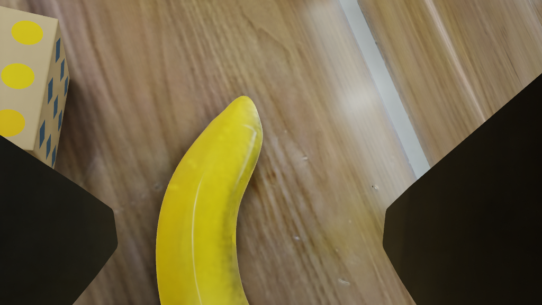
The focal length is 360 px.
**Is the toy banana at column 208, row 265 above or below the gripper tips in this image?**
below

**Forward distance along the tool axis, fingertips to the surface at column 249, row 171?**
3.6 inches

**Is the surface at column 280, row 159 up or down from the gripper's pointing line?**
down

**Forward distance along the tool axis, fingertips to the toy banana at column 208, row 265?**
2.2 inches

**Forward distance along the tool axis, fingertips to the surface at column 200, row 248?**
2.3 inches

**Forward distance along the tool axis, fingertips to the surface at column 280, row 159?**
5.3 inches

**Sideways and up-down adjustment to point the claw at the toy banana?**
0.9 inches to the left; 2.0 inches down

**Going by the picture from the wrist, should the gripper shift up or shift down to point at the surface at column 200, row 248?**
down

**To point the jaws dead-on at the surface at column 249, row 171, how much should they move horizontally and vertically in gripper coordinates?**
0.2 inches to the left; 0.7 inches down

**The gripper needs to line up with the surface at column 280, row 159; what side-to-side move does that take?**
0.5 inches to the right

